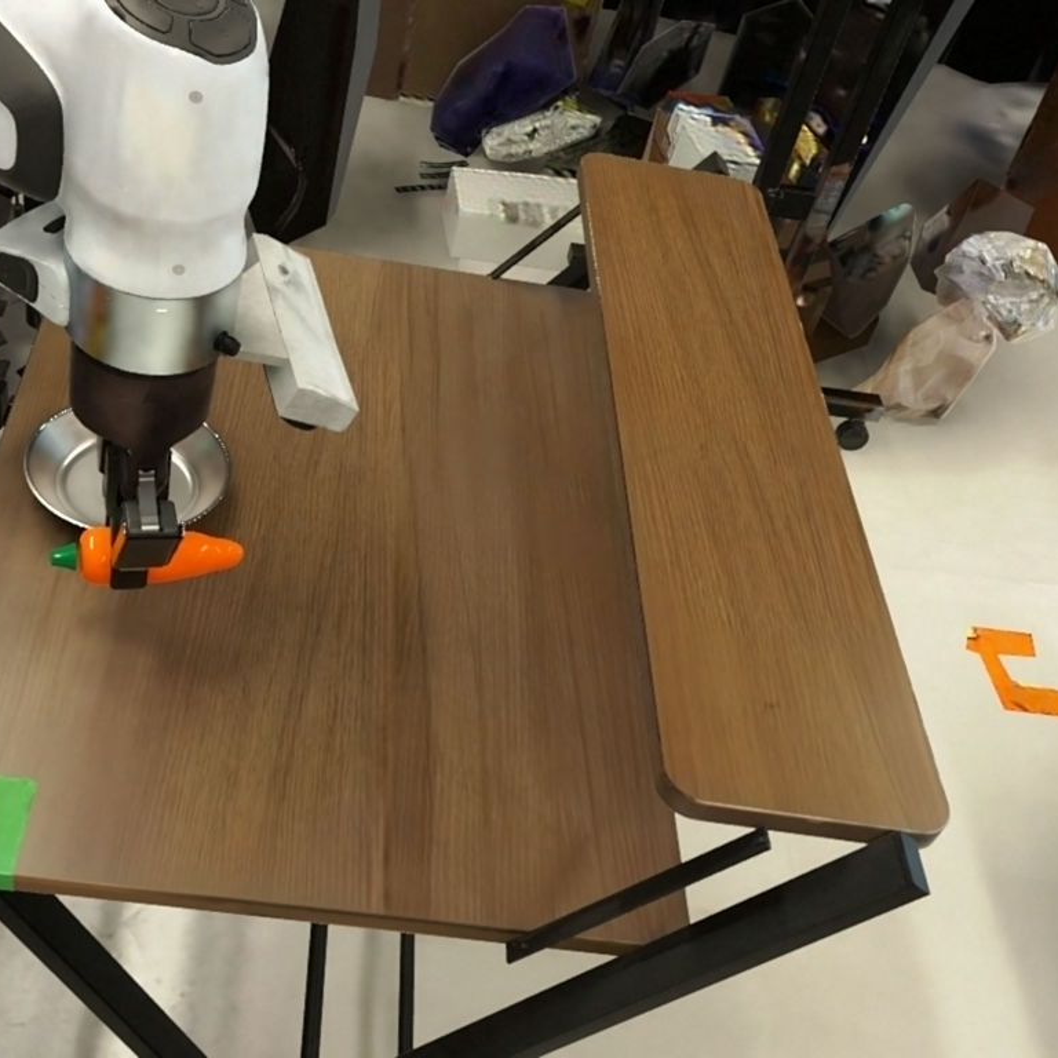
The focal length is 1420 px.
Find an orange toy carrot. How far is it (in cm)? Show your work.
Position in the image: (92, 564)
Edge pixels: (95, 527), (95, 583)
Apparent size = 583 − 527 = 56 px
Physical size ≈ 3.3 cm
Depth = focal length × physical size ÷ apparent size = 1420 × 3.3 ÷ 56 = 83.7 cm
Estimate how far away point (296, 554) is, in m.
0.944
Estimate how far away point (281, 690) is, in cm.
85.9
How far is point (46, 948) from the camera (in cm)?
79.8
